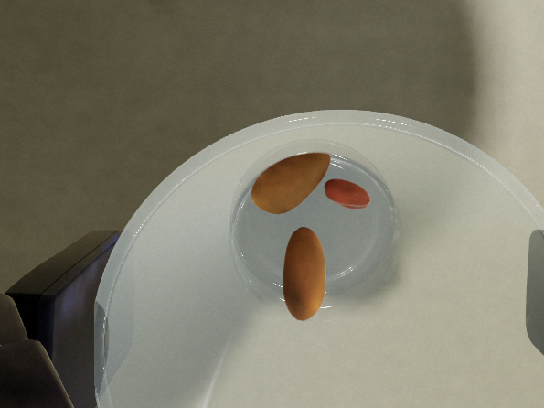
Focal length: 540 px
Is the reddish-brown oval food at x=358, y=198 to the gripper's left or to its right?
right
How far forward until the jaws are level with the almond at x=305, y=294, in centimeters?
2.8
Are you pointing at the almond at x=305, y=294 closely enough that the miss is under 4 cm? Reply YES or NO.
YES
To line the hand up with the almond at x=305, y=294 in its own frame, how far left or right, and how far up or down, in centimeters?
0.3 to the left; 1.7 down
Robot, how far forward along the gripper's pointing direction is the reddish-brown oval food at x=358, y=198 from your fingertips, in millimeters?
28
